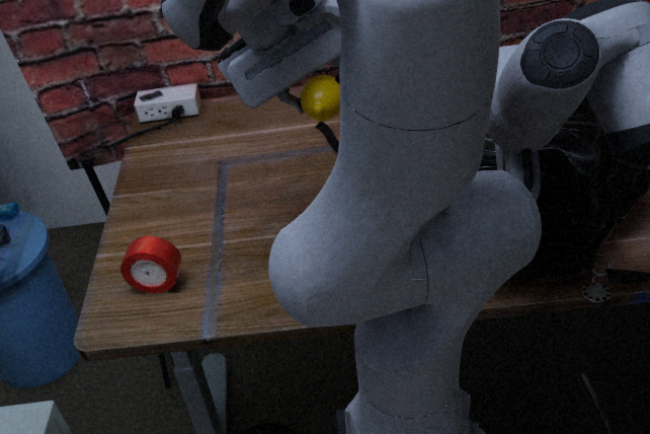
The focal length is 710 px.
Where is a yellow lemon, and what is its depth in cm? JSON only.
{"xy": [327, 92], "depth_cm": 96.8}
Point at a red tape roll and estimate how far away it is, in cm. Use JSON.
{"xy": [152, 267], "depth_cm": 112.2}
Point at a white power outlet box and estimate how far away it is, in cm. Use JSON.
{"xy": [177, 101], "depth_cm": 155.0}
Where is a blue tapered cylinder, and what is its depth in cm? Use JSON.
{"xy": [35, 328], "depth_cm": 206.7}
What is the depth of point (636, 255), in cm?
107.5
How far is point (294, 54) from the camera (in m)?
0.964
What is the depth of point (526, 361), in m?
2.012
